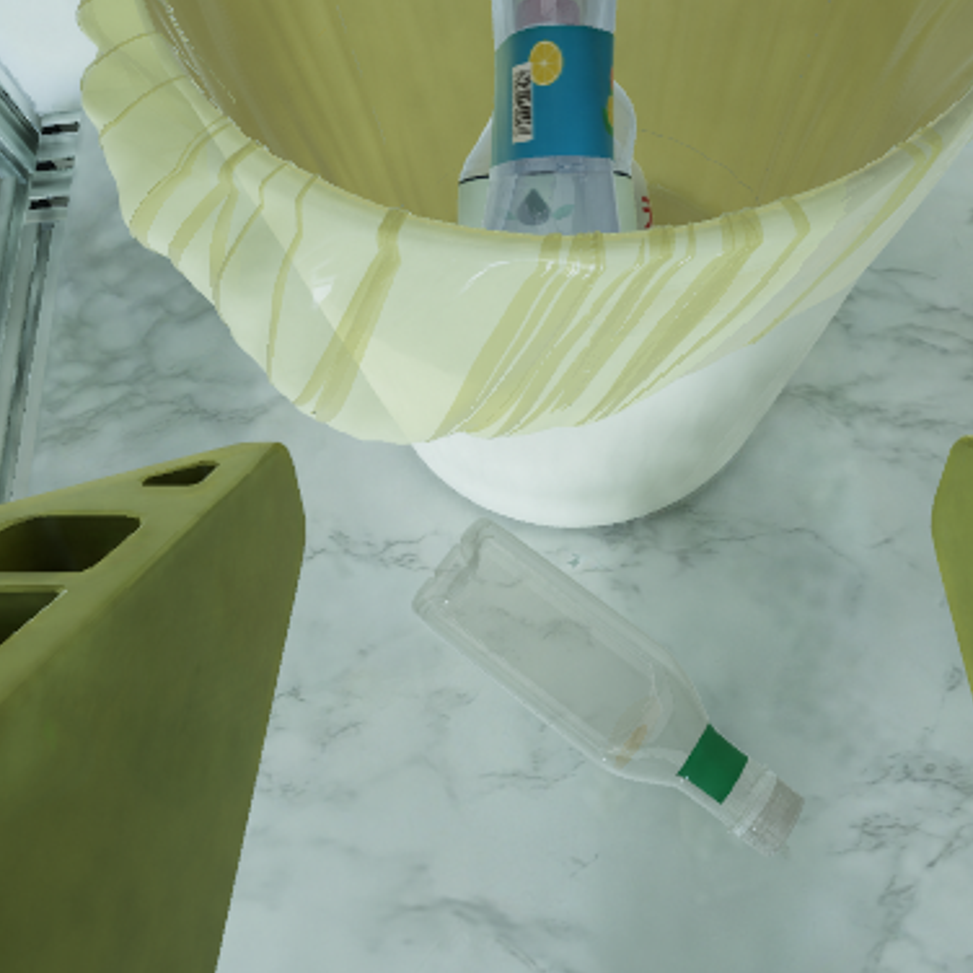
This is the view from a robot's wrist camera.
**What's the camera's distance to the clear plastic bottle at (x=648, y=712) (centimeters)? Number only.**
39.1

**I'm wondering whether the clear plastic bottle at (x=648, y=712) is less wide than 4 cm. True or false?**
False

